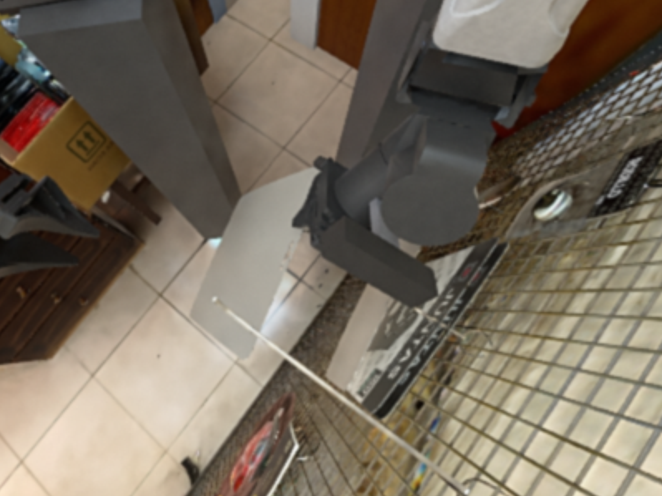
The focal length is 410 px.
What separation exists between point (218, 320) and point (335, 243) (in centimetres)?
31.0

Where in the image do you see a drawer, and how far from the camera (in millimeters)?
[75, 297], 1108 millimeters

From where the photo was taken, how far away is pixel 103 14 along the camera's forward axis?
0.366 metres

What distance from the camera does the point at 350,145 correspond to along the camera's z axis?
0.920 m

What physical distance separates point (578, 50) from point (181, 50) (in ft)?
2.978

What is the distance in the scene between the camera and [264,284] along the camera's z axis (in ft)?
1.561

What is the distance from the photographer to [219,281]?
2.060 feet

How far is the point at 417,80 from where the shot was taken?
12.12 inches

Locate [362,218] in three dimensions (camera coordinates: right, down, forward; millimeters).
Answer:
(21, -28, 378)

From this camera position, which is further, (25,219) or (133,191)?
(133,191)

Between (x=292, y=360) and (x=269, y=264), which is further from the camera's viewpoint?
(x=269, y=264)

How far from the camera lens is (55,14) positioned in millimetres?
361

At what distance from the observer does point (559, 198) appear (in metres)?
0.524

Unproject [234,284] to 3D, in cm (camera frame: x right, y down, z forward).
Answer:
(-13.8, 5.0, 55.9)

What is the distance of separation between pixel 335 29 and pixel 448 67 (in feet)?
4.223

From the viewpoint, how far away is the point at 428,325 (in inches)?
20.50

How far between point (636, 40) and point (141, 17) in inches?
39.25

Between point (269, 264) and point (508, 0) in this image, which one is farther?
point (269, 264)
